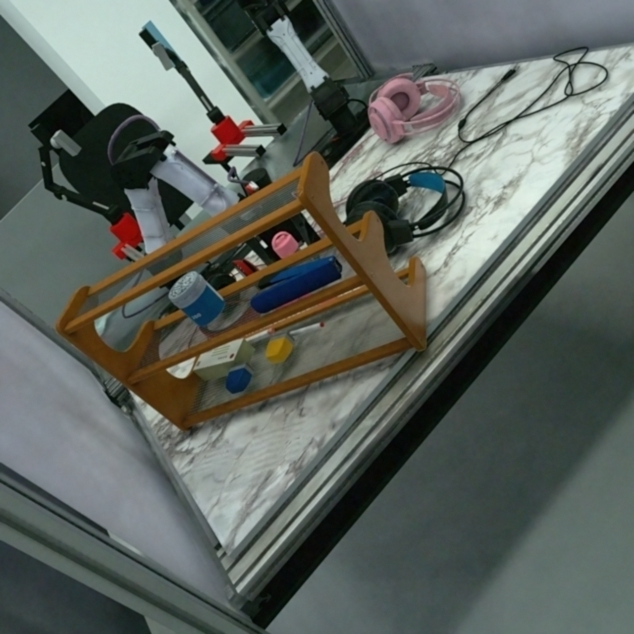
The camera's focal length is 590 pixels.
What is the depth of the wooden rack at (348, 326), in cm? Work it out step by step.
Physical size: about 30.0 cm
Opposite edges: (197, 225), (293, 390)
Size in pixels = sqrt((293 - 197)^2 + (390 - 225)^2) = 191 px
Distance = focal length * physical size / size in pixels = 590 * 30.0 / 191 = 92.7 cm
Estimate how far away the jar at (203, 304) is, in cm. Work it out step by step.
Physical size: about 6.2 cm
Opposite edges: (190, 318), (216, 291)
Size in pixels = sqrt((216 - 190)^2 + (318 - 291)^2) = 37 px
Distance = focal length * physical size / size in pixels = 590 * 6.2 / 37 = 98.9 cm
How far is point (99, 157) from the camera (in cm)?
259.7
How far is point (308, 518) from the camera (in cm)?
80.0
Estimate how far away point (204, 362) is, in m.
1.108
